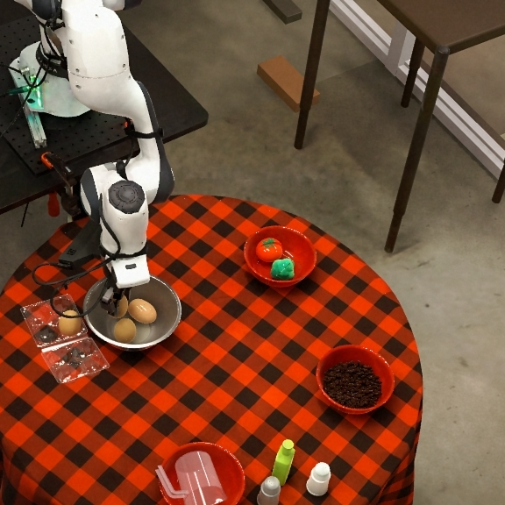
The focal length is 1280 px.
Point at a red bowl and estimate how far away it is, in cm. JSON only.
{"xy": [387, 373], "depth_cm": 265.1}
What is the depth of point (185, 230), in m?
2.863
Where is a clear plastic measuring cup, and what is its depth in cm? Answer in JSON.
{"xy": [188, 469], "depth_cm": 239.1}
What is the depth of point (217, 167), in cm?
403.1
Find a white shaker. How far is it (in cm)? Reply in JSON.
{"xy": [316, 485], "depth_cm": 246.3}
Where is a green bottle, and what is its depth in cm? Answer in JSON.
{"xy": [281, 463], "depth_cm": 242.9}
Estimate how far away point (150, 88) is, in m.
2.989
